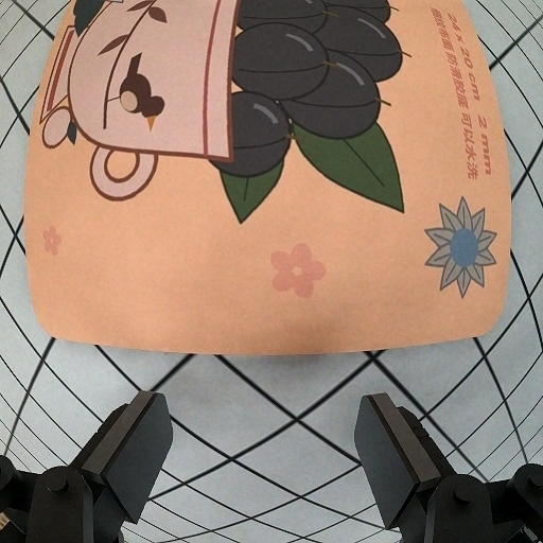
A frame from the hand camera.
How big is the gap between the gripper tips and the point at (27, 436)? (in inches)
7.2 inches.
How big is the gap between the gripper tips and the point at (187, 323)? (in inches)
1.6 inches.
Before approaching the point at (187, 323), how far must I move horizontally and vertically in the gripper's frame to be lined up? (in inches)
1.0 inches to the left / 1.1 inches up.
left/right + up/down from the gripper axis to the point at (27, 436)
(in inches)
6.5 inches to the left / 2.8 inches down.
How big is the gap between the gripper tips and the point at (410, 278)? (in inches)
2.7 inches.
